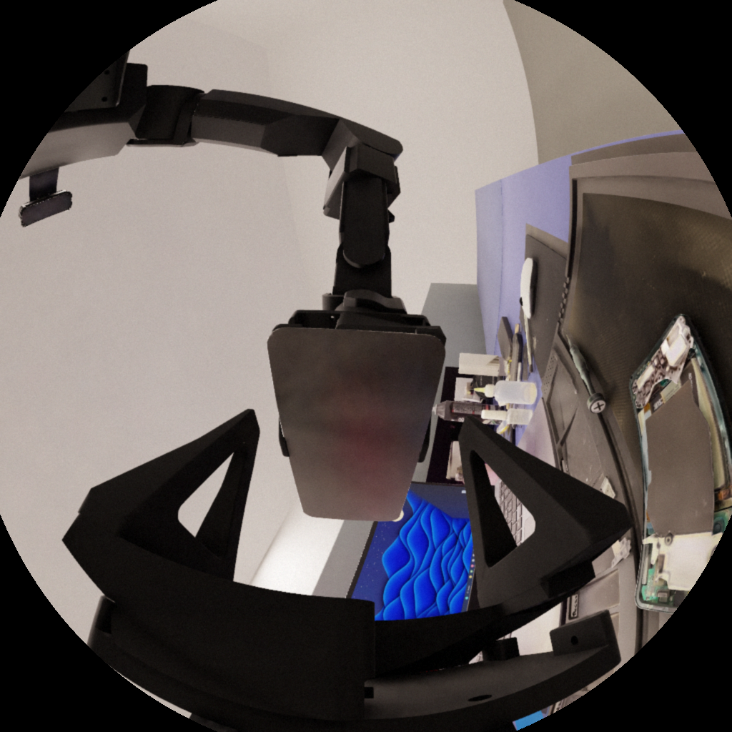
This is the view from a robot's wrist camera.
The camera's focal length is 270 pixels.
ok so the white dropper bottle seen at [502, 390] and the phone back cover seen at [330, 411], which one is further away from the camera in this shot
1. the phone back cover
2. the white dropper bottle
2.
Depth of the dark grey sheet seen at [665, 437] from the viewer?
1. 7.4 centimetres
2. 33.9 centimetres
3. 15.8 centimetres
1.
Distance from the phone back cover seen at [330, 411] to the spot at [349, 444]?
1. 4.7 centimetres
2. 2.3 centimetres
2.
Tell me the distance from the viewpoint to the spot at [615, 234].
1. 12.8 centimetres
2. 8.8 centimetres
1.
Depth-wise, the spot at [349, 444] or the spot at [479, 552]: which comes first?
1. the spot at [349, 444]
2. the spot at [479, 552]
2.
